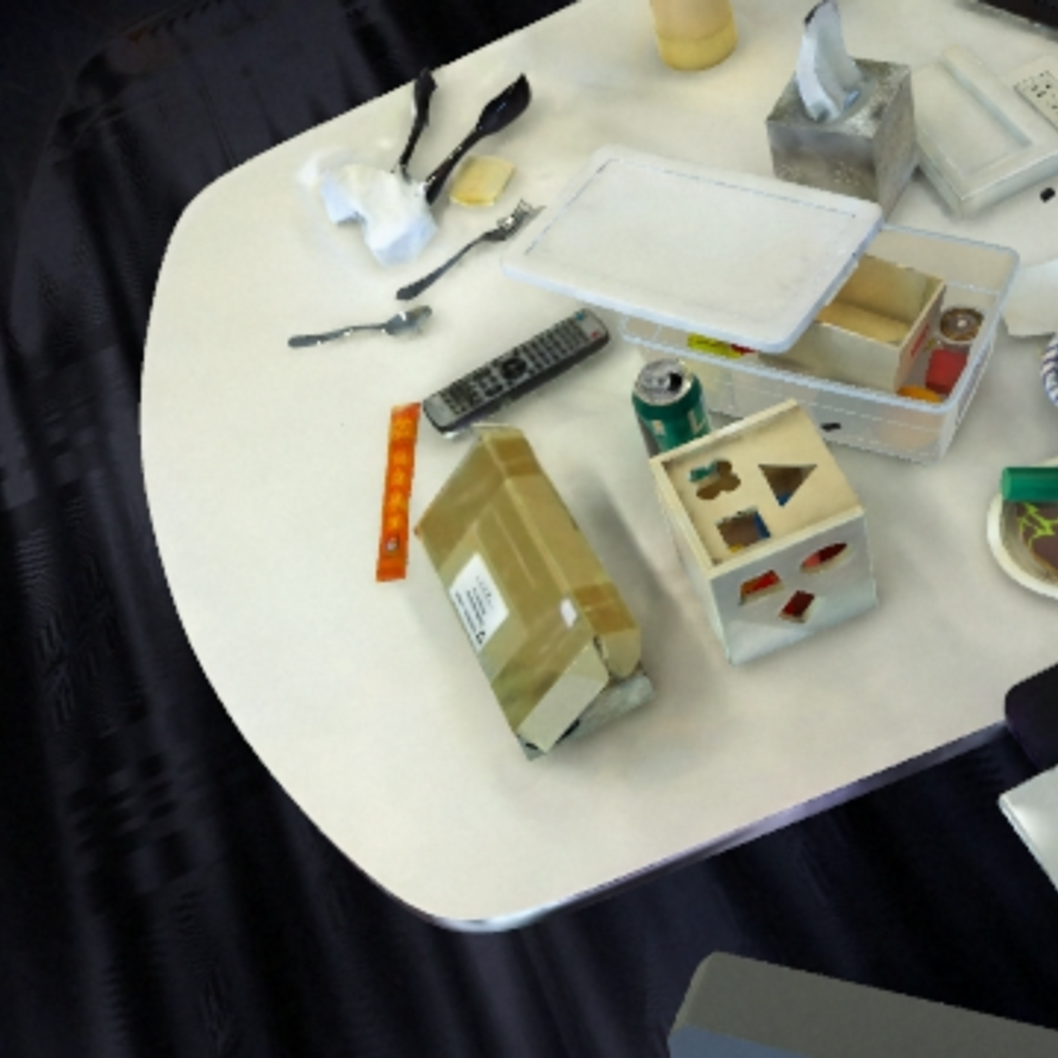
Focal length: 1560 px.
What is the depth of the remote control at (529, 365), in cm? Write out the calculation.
Physical span ≈ 20.4 cm
Opposite edges: (431, 422), (603, 323)
Apparent span = √((603 − 431)² + (422 − 323)²) = 198 px
Distance = focal length × physical span ÷ apparent span = 1560 × 20.4 ÷ 198 = 160.7 cm
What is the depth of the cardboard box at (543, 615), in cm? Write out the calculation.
Physical span ≈ 27.5 cm
Opposite edges: (464, 456), (599, 725)
Apparent span = √((599 − 464)² + (725 − 456)²) = 301 px
Distance = focal length × physical span ÷ apparent span = 1560 × 27.5 ÷ 301 = 142.5 cm
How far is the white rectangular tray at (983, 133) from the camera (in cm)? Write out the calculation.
Physical span ≈ 12.7 cm
Opposite edges: (926, 173), (1017, 99)
Apparent span = √((1017 − 926)² + (173 − 99)²) = 117 px
Distance = focal length × physical span ÷ apparent span = 1560 × 12.7 ÷ 117 = 169.3 cm
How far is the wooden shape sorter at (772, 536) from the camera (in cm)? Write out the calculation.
Physical span ≈ 19.5 cm
Opposite edges: (725, 426), (813, 633)
Apparent span = √((813 − 725)² + (633 − 426)²) = 225 px
Distance = focal length × physical span ÷ apparent span = 1560 × 19.5 ÷ 225 = 135.2 cm
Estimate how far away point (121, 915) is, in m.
2.214
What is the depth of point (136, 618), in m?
2.526
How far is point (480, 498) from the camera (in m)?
1.398
